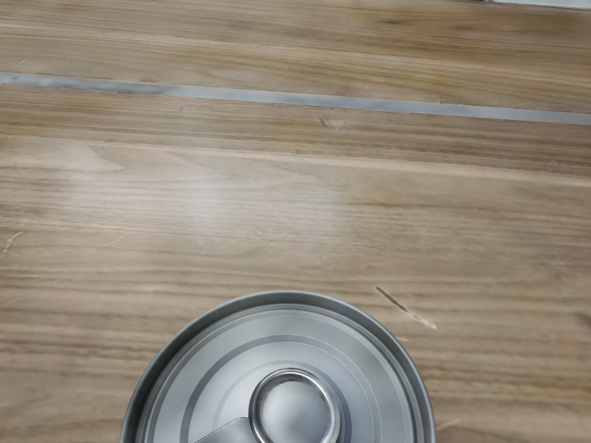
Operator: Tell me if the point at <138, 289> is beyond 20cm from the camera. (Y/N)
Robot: Y
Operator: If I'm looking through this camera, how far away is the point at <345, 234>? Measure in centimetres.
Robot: 27.2cm.
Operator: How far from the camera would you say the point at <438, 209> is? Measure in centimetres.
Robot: About 28.7cm.
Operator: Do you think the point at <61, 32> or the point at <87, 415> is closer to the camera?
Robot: the point at <87, 415>
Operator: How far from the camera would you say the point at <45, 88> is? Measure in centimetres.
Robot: Maybe 38.6cm.
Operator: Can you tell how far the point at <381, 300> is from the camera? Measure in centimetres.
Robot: Roughly 23.9cm.
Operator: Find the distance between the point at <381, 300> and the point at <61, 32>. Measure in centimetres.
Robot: Looks like 42.0cm.
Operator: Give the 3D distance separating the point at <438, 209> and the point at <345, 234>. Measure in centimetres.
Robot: My estimate is 6.7cm.
